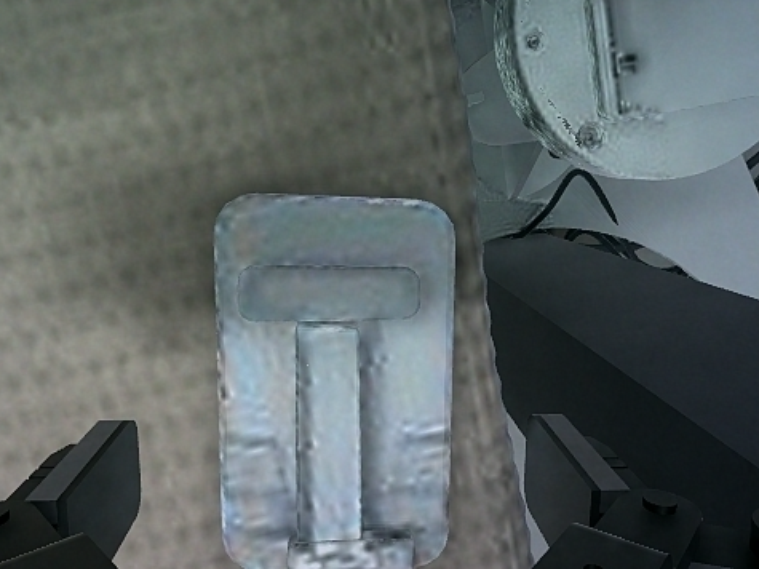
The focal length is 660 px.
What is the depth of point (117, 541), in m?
0.129
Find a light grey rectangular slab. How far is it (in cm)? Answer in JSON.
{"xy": [358, 338], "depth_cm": 18.0}
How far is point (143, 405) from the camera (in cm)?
19.4
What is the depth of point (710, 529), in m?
0.105
